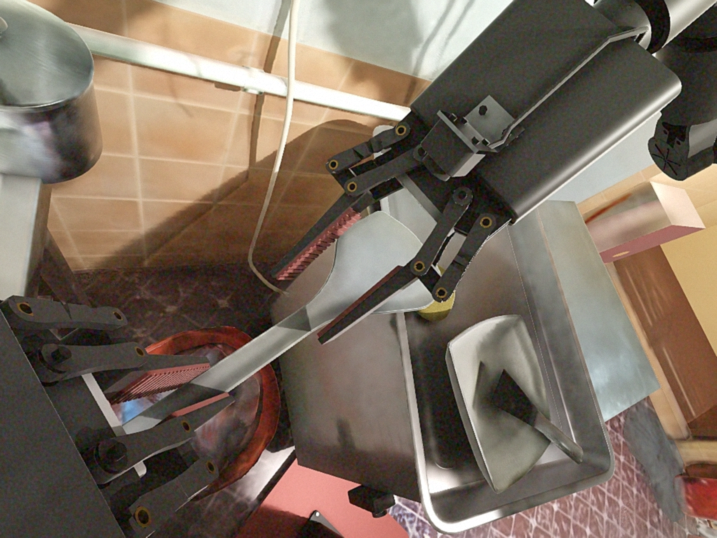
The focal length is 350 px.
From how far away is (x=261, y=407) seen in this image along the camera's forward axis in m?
0.802

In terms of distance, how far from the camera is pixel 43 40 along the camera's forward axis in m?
0.302

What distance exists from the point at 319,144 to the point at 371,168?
519 millimetres

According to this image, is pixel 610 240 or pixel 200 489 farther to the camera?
pixel 610 240

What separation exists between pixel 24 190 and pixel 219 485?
59.6 centimetres

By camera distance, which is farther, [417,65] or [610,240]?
[610,240]

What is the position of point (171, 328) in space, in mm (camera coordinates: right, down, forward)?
(-567, 179, 1061)

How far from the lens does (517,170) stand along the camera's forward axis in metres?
0.185

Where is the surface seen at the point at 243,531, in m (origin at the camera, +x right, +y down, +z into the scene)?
(-0.308, 0.700, 0.936)

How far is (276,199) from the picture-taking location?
0.887 meters

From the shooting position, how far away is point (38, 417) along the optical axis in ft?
0.284

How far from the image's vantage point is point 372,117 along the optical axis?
678 millimetres

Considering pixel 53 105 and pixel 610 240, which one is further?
pixel 610 240

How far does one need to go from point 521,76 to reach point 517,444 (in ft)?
1.658

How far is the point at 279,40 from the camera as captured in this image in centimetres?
48.9

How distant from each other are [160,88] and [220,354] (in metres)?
0.519

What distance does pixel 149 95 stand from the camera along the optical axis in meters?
0.523
